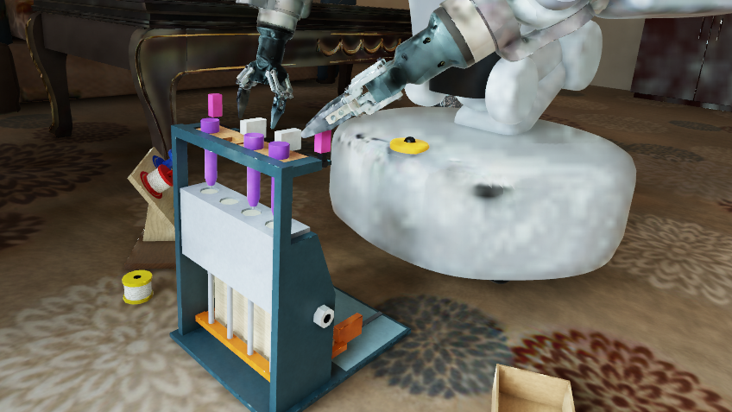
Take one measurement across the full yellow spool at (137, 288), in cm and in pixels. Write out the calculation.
Actual span ≈ 5.7 cm
Opposite edges: (136, 270), (138, 303)
Apparent span = √((138 - 136)² + (303 - 270)²) = 33 px
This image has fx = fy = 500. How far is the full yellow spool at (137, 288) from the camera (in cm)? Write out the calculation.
Distance = focal length × actual span / apparent span = 500 × 5.7 / 33 = 86.4 cm
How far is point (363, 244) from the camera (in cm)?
110.4
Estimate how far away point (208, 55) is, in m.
1.335
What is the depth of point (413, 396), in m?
0.679
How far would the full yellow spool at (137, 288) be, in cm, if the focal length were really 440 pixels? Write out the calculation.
Distance = focal length × actual span / apparent span = 440 × 5.7 / 33 = 76.0 cm
